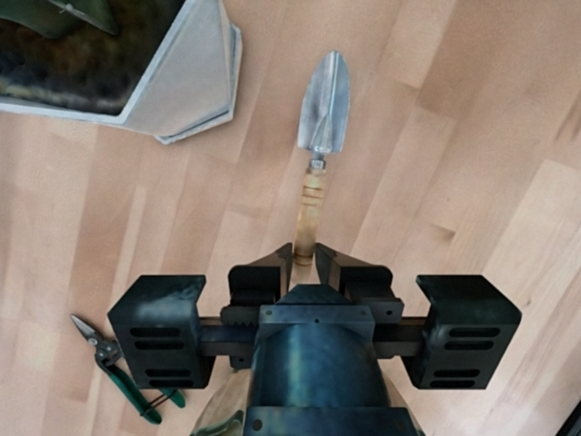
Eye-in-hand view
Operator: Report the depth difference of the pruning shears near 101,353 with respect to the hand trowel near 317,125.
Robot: 9.4 centimeters, approximately.
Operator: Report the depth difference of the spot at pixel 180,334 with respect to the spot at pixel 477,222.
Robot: -14.8 centimeters, approximately.
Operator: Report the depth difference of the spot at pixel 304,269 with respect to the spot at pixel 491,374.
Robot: 7.9 centimeters, approximately.
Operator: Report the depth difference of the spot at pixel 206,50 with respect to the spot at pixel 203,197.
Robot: -12.5 centimeters, approximately.
